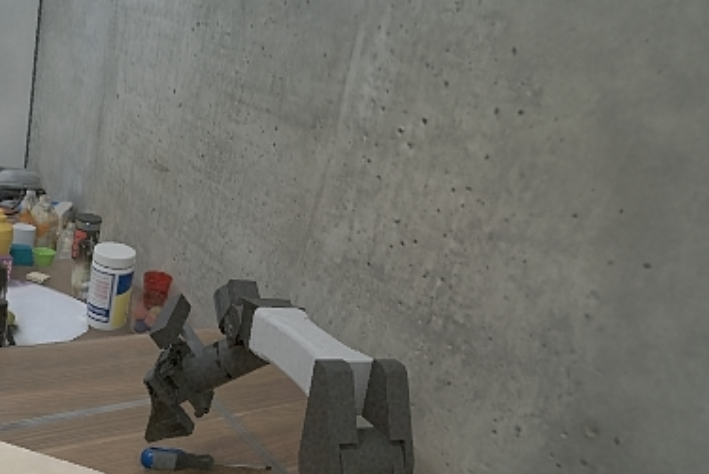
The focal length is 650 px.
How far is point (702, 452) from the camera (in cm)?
80.6
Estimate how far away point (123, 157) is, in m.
2.103
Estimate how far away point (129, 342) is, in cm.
139.6
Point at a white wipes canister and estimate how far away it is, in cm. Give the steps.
Location: (117, 276)
Edge pixels: (105, 330), (115, 243)
Apparent size = sqrt((115 - 105)**2 + (330 - 243)**2) = 88 px
Actual size ~ 22.6 cm
Distance = focal length * actual size / apparent size = 650 * 22.6 / 88 = 166.9 cm
